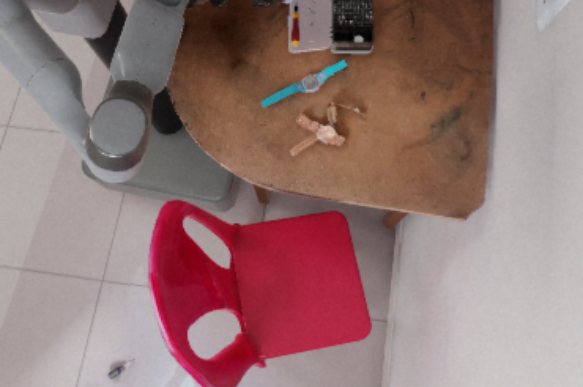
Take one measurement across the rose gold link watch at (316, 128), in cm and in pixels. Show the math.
Physical span ≈ 11.1 cm
Edge pixels: (297, 119), (343, 142)
Span in pixels = √((343 − 297)² + (142 − 119)²) = 51 px
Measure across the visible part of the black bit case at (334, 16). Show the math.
Physical span ≈ 19.7 cm
Edge pixels: (288, 16), (373, 16)
Span in pixels = 373 − 288 = 85 px
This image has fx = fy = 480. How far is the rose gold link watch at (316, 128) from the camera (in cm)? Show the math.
Distance = focal length × physical span / span in pixels = 480 × 11.1 / 51 = 104.5 cm
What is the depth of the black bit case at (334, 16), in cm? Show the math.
Distance = focal length × physical span / span in pixels = 480 × 19.7 / 85 = 111.2 cm
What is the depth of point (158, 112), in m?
1.652
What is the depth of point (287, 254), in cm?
151.0
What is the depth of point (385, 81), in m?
1.078
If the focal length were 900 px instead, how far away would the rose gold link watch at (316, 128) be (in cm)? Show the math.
Distance = focal length × physical span / span in pixels = 900 × 11.1 / 51 = 195.9 cm
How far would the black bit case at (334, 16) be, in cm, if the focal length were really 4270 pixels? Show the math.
Distance = focal length × physical span / span in pixels = 4270 × 19.7 / 85 = 989.6 cm
